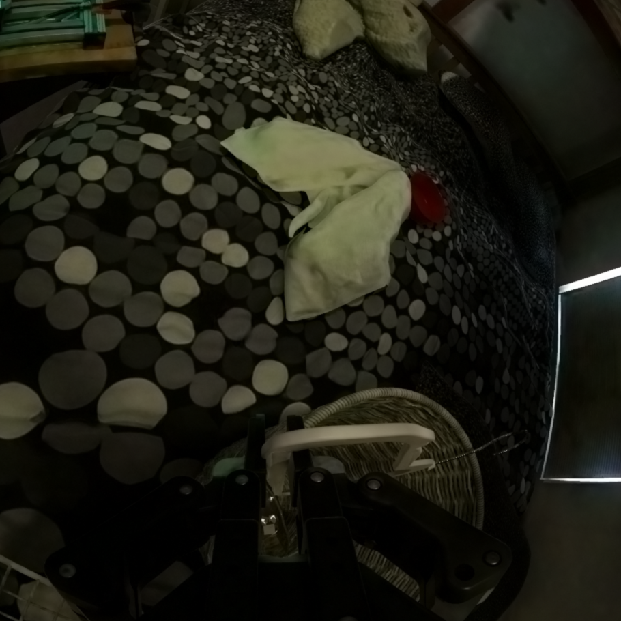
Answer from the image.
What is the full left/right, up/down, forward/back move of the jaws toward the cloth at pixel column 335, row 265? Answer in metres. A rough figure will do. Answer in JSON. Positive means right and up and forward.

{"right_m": 0.10, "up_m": 0.00, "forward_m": 0.38}

